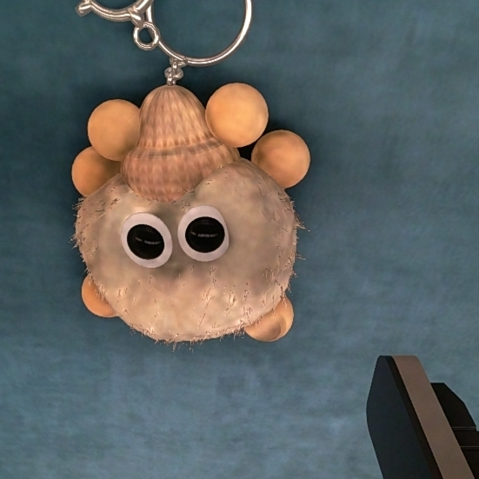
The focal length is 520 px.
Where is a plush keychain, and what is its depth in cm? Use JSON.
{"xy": [169, 274], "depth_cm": 15.0}
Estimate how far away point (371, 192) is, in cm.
17.1
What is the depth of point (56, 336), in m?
0.205
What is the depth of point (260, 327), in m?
0.159
